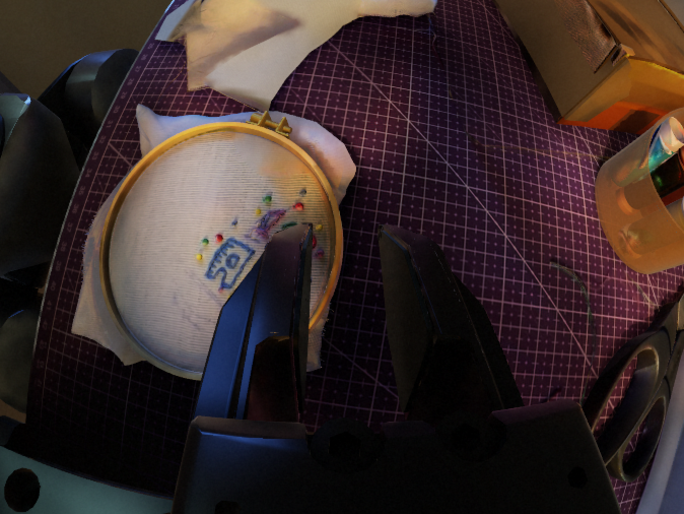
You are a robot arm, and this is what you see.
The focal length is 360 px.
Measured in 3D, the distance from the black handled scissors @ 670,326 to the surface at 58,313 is 12.1 inches.
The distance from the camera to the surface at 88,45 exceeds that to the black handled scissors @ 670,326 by 19.4 inches.
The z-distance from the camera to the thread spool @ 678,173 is 4.4 inches.
